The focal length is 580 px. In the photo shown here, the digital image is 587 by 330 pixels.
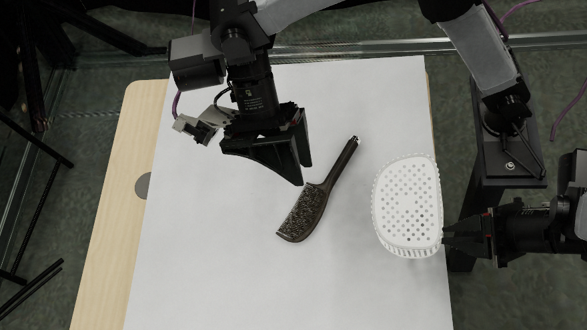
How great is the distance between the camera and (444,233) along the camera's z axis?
61.87 inches

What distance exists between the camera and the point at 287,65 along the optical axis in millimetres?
1122

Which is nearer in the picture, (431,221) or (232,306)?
(431,221)

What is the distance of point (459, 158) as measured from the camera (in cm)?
168.1

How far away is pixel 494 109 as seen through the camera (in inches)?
34.92

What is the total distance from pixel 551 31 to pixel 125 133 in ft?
4.655

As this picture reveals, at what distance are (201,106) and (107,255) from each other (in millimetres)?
322

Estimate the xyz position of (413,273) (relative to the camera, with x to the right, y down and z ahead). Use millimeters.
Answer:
(182, 163, 879)

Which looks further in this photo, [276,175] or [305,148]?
[276,175]

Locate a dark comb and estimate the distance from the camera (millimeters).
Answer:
(323, 189), 958 millimeters

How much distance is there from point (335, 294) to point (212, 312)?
19.0cm

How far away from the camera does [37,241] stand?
67.84 inches

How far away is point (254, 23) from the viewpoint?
0.683 meters

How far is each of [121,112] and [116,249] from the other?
0.967ft

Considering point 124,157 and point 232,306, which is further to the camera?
point 124,157

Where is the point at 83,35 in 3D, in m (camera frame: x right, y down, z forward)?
(-0.781, -0.482, 2.144)

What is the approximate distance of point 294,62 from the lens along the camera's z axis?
1.944 m

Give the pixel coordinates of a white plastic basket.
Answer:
[435,189]

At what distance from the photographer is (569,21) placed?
1880 millimetres
